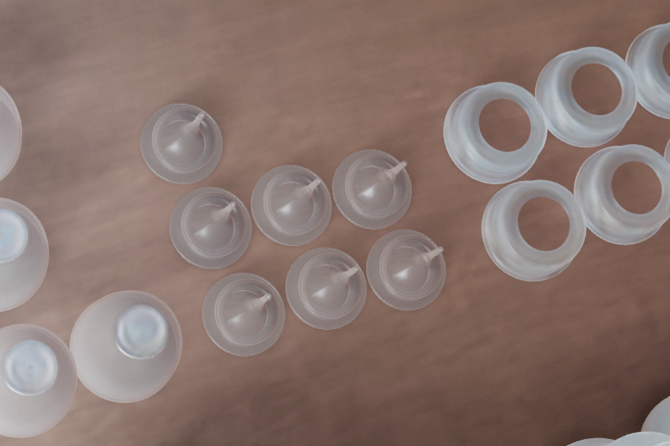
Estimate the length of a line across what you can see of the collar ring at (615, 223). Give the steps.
Physical span ≈ 4.4 cm
Opposite edges: (621, 145), (621, 244)
Apparent span = 244 - 145 = 99 px
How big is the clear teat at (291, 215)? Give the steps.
Physical span ≈ 3.5 cm
Opposite edges: (291, 164), (291, 246)
Apparent span = 246 - 164 = 82 px
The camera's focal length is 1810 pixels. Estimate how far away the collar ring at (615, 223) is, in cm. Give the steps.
Distance from the camera = focal length * physical span / apparent span = 1810 * 4.4 / 99 = 80.4 cm
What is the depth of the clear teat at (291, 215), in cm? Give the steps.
Distance from the camera = focal length * physical span / apparent span = 1810 * 3.5 / 82 = 77.3 cm
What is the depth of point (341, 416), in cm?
75.5
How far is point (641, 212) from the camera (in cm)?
80.2
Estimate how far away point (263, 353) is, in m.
0.753
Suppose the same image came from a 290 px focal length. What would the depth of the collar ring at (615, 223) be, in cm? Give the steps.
Distance from the camera = focal length * physical span / apparent span = 290 * 4.4 / 99 = 12.9 cm
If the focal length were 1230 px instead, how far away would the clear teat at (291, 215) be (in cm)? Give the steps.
Distance from the camera = focal length * physical span / apparent span = 1230 * 3.5 / 82 = 52.5 cm
